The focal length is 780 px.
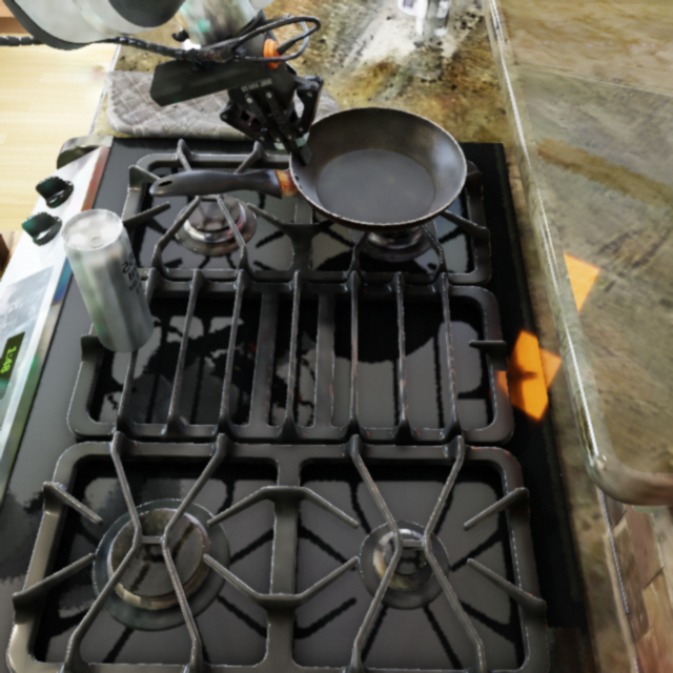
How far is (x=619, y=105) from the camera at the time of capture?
885 mm

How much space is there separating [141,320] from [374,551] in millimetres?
322

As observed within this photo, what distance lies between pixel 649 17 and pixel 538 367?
498mm

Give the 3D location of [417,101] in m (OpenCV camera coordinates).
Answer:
(0.123, -0.354, 1.172)

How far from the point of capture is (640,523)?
0.681m

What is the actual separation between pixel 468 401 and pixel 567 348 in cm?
17.7

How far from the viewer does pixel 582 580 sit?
72.2cm

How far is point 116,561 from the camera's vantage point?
0.700 meters

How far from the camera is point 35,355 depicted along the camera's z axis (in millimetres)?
868

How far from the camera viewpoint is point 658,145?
0.841 m

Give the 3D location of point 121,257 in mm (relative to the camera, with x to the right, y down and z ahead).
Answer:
(-196, -72, 709)

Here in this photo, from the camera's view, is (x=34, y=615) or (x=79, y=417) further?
(x=79, y=417)

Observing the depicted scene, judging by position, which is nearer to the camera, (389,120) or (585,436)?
(585,436)

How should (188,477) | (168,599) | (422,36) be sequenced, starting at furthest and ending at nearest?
(422,36), (188,477), (168,599)

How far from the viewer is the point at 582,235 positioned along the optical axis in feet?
2.479

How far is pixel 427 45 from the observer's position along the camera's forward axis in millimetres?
1265

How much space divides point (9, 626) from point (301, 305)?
0.447 m

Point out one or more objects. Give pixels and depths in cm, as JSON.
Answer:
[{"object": "stove knob", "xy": [49, 227], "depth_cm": 100.9}, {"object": "pan", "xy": [360, 175], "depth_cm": 92.9}, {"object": "grate", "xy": [300, 240], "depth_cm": 93.7}, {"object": "tall silver can", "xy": [105, 290], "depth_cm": 72.5}]
